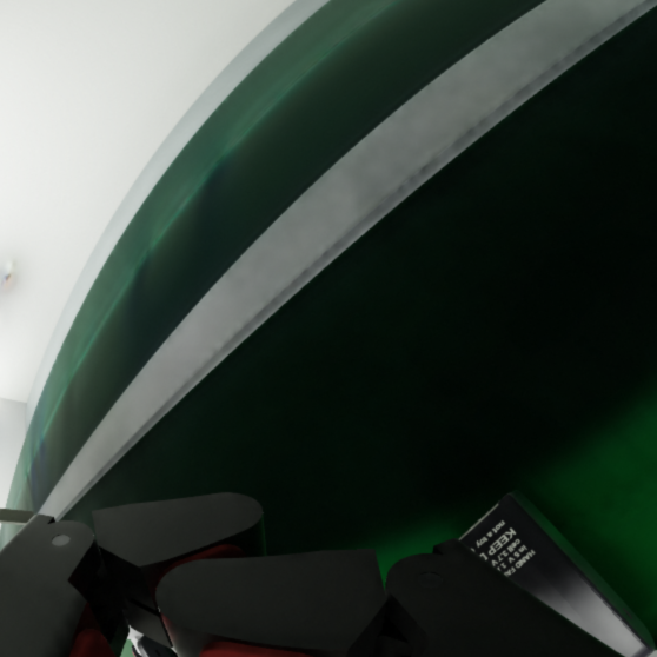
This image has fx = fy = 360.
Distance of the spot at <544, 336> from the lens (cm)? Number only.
16.3
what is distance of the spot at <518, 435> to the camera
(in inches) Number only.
6.2
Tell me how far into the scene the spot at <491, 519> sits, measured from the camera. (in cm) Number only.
12.7
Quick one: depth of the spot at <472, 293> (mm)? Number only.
193
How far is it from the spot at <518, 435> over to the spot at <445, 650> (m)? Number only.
0.133
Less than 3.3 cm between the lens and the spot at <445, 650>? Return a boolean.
False
